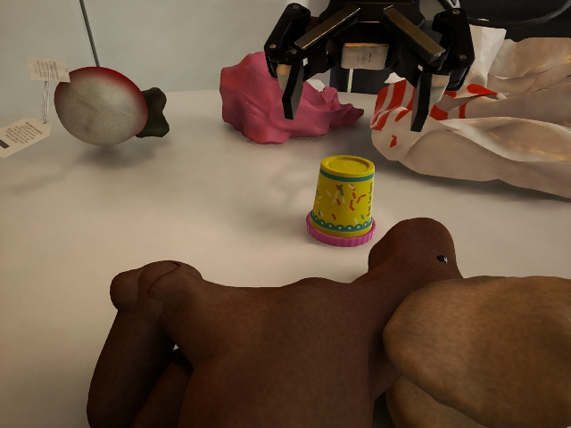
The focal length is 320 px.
**Depth to the plush radish at (90, 107), please. Answer in millimeters.**
Somewhere near 309 millimetres.

**Is the spot at (157, 139) nearer to the point the photo was taken from than the spot at (467, 248)?**
no

**What is the distance between the plush radish at (90, 107) and the spot at (329, 119), measured point to point (millimeters)?**
The distance is about 312 millimetres.

**Say how far the spot at (157, 139) is from the spot at (467, 248). Answer in millimeters.**
It's about 399 millimetres.

**which is deeper the spot at (304, 20) or the spot at (73, 125)**
Farther: the spot at (73, 125)

